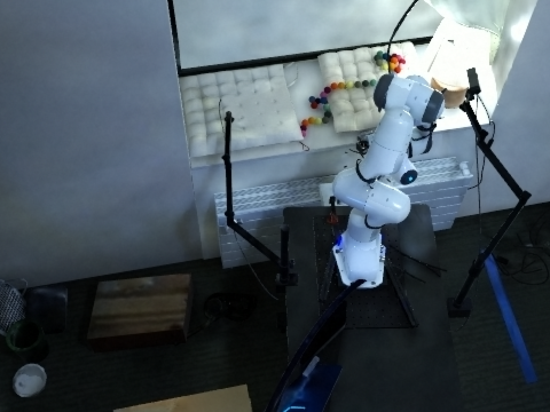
- More than 1.5 meters between the camera and the cream cushion at (259, 102)? (Y/N)
- Y
- how far is it the colourful ball garland at (320, 103) to the cream cushion at (259, 102)
- ~0.25 meters
- Can you estimate how far the spot at (435, 210) is from the spot at (324, 246)?
- ~0.83 meters
